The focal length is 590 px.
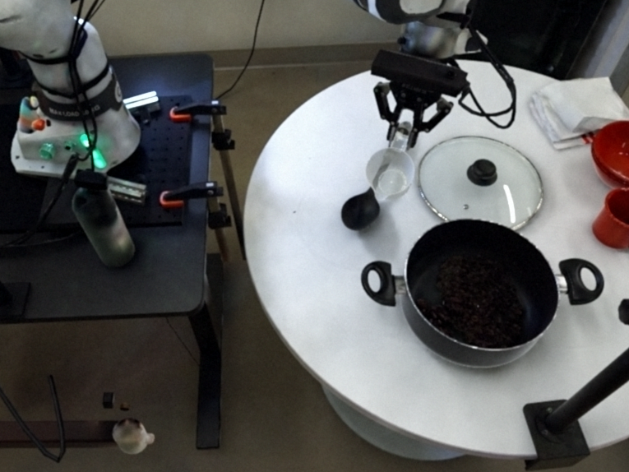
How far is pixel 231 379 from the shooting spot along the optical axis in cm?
174.3

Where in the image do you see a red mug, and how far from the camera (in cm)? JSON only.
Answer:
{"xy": [604, 224], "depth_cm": 112.0}

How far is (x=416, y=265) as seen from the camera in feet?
3.600

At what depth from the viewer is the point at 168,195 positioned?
3.232 ft

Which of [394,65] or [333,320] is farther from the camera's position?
[333,320]

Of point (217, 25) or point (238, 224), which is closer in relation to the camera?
point (238, 224)

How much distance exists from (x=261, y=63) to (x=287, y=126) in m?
1.282

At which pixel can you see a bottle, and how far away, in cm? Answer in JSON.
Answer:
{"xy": [110, 234], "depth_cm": 86.9}

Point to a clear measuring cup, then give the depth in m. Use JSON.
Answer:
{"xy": [395, 163], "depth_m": 1.086}

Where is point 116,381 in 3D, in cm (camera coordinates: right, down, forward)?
(-58.7, 42.8, 173.2)

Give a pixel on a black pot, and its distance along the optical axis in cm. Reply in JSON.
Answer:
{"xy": [538, 314], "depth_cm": 104.1}

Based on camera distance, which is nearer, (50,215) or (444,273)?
(50,215)

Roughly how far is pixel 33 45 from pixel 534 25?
1.361 m

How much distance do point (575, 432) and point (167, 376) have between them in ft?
3.802

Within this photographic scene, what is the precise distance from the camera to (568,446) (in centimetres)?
94.0

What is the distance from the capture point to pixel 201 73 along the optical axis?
1.197 meters

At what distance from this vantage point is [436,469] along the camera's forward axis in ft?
5.319

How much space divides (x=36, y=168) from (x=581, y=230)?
100.8 centimetres

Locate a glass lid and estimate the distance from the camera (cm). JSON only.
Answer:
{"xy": [475, 192], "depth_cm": 117.8}

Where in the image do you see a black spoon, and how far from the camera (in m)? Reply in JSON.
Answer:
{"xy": [357, 214], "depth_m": 1.178}

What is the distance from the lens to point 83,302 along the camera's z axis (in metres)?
0.908

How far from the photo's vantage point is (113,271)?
0.938 m

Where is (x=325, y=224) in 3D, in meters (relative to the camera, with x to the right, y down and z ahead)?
(0.019, -0.024, 1.168)
